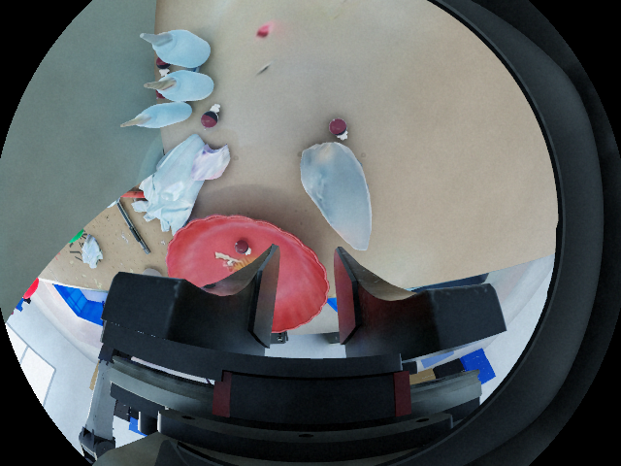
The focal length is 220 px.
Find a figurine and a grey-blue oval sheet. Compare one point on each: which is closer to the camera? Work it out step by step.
Figurine: pixel (211, 116), depth ≈ 20.2 cm
Grey-blue oval sheet: pixel (352, 217), depth ≈ 23.2 cm
Depths: 20.2 < 23.2
Closer: figurine
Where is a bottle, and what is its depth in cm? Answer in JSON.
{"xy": [181, 49], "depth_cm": 12.3}
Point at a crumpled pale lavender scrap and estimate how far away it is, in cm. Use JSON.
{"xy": [216, 164], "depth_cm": 23.8}
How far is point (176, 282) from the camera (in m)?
0.034
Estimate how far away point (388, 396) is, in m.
0.026
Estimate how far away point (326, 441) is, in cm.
2.1
